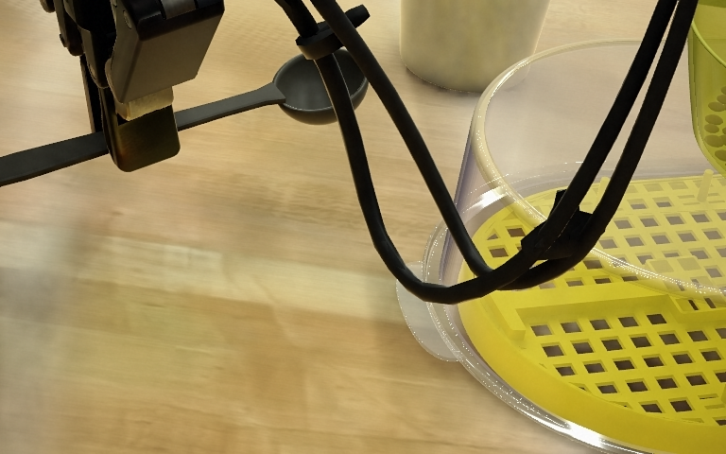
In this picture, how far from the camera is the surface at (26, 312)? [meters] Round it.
About 0.53 m.
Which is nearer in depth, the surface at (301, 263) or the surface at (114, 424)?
The surface at (114, 424).
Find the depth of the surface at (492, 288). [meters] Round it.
About 0.38 m.
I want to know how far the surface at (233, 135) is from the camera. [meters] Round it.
About 0.64 m.
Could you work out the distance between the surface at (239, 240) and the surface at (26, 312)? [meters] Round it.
About 0.09 m.
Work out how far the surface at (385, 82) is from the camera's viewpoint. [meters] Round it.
About 0.40 m.
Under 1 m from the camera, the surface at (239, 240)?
Yep.
